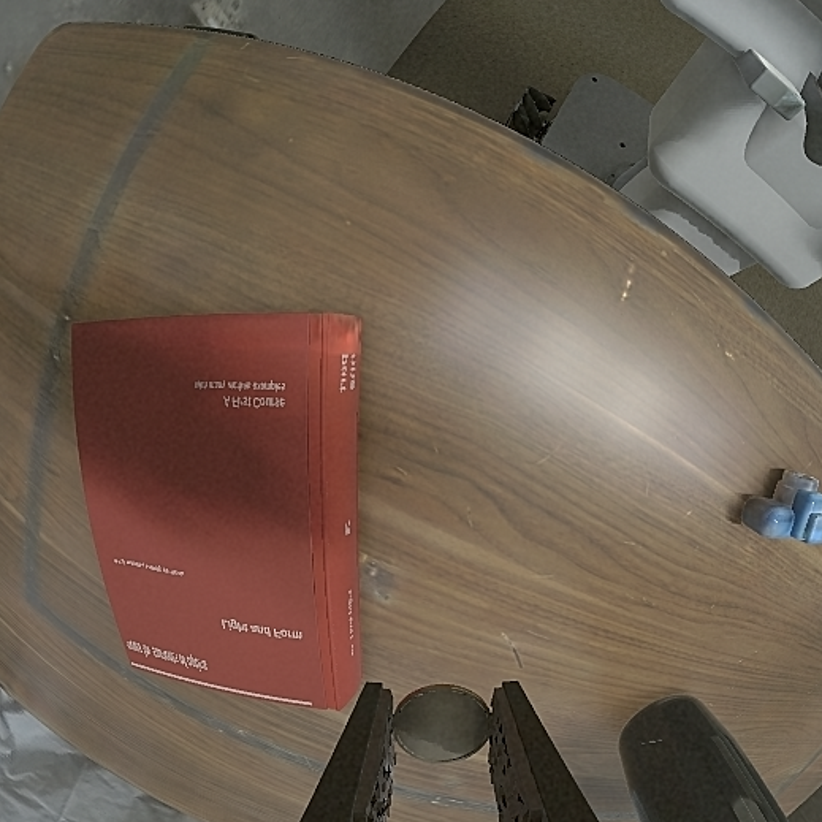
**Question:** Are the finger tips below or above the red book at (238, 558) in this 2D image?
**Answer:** The finger tips appear below the red book at (238, 558) in the 2D image.

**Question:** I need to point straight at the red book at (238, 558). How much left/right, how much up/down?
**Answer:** Translate 10.5 cm left and 1.6 cm up.

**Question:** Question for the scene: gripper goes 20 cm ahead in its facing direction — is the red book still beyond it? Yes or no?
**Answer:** No.

